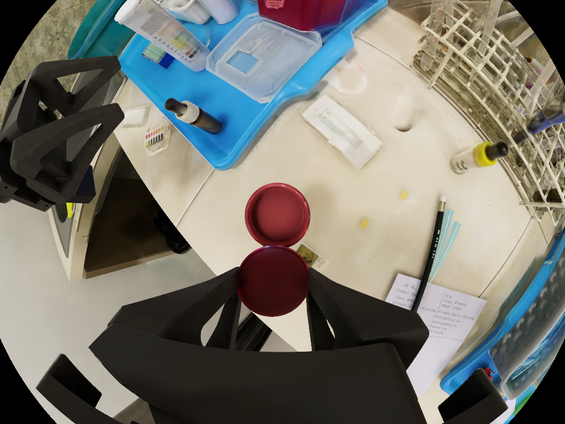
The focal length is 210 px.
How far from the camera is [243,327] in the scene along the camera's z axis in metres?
0.563

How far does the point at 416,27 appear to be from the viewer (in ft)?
0.524

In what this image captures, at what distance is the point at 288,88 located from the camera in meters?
0.185

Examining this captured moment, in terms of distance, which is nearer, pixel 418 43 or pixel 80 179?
pixel 80 179

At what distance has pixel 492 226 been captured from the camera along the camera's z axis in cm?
15.3

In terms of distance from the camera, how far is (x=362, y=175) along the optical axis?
7.67 inches

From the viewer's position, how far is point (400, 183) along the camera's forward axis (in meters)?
0.185

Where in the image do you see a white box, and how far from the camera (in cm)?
(324, 107), 18.8 cm

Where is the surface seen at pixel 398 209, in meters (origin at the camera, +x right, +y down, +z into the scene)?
(0.113, -0.002, 0.186)

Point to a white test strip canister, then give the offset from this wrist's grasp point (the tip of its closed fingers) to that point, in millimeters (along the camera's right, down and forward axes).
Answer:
[181,48], offset (-117, -233, 67)

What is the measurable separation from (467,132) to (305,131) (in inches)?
7.22

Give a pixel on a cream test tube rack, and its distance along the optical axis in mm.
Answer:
(456, 49), 94 mm

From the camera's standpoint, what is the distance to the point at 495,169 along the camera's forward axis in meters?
0.149

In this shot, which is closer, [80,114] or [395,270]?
[80,114]

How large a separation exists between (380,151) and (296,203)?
120 millimetres

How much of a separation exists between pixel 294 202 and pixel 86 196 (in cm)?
21.7

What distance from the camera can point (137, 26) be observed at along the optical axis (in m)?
0.121

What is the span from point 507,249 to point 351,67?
0.279m

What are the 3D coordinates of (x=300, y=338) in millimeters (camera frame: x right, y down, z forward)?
(22, 148, 219)

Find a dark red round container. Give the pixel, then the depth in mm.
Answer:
(263, 269), 109 mm

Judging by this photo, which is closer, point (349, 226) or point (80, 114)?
point (80, 114)
